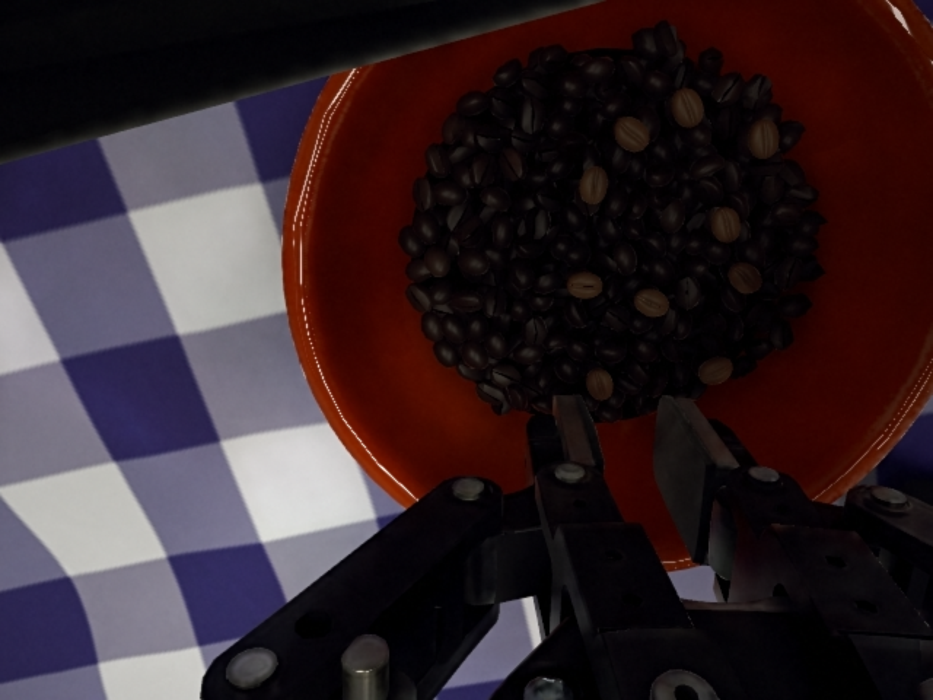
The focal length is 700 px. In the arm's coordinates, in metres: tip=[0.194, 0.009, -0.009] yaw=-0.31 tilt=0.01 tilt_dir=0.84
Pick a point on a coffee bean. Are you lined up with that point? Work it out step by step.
Coffee bean: at (601, 376)
Going straight down, the gripper lands at: (594, 380)
Gap right in the picture ≈ 0.002 m
Gap up in the picture ≈ 0.002 m
Picture right, in the arm's axes = (cos(yaw), sin(yaw)) = (cos(-0.31), sin(-0.31)) = (0.952, -0.305)
Picture up, in the arm's axes = (-sin(yaw), cos(yaw)) = (0.305, 0.952)
Move = gap right × picture right + gap up × picture up = 0.002 × (0.952, -0.305) + 0.002 × (0.305, 0.952) = (0.003, 0.001) m
Target = tip + move = (0.194, 0.009) + (0.003, 0.001) = (0.197, 0.010) m
Distance to move = √(0.003² + 0.001²) = 0.003 m
Lined up (within 0.02 m)? 0.003 < 0.02, so yes
